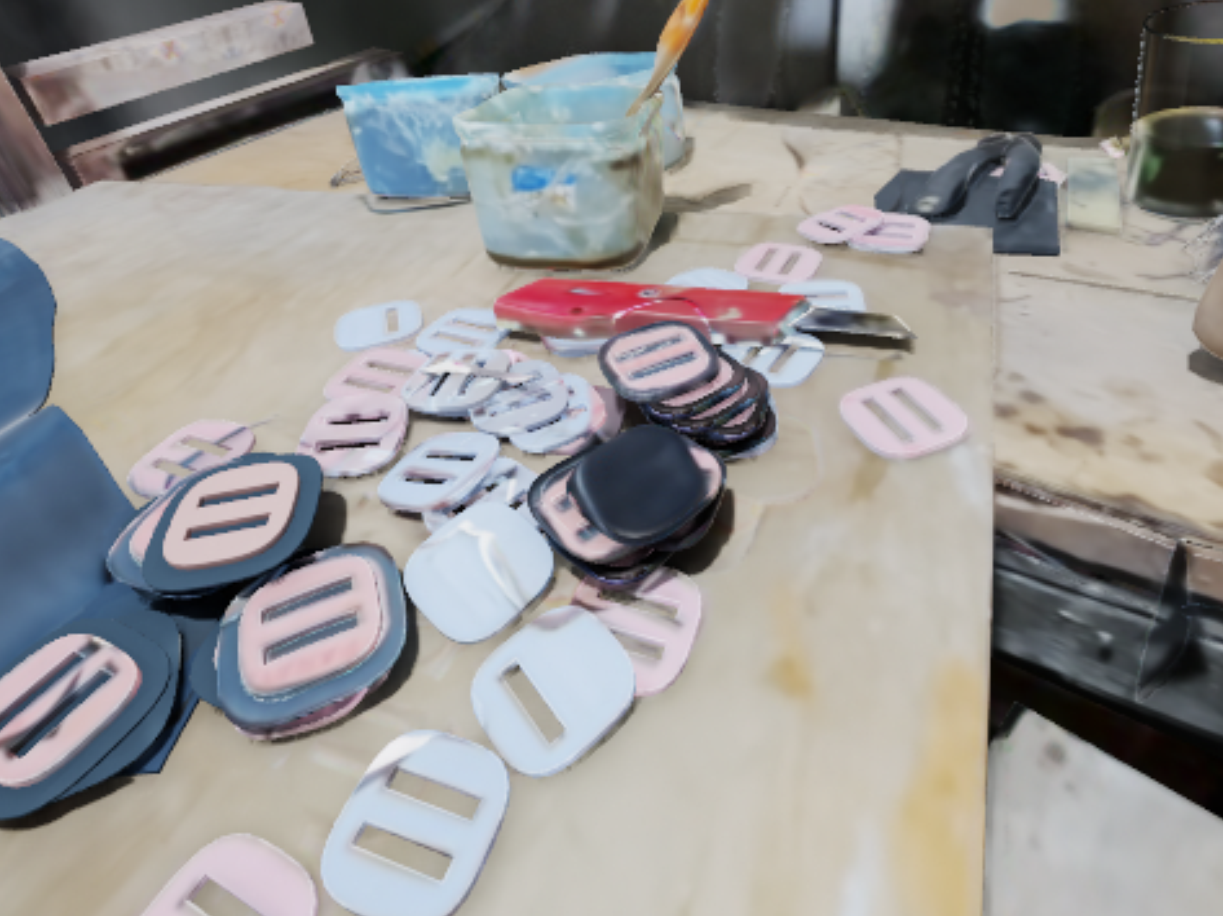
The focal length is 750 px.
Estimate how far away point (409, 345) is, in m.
0.371
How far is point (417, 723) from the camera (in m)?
0.217
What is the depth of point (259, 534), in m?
0.244
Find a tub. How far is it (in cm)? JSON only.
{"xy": [585, 172], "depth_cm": 38.2}
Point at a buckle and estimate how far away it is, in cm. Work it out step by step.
Pixel: (691, 358)
Edges: (605, 379), (710, 344)
Size in the image = √((710 - 605)² + (379 - 344)²) = 111 px
Physical size ≈ 4.4 cm
Depth = focal length · physical size / size in the image = 750 · 4.4 / 111 = 29.7 cm
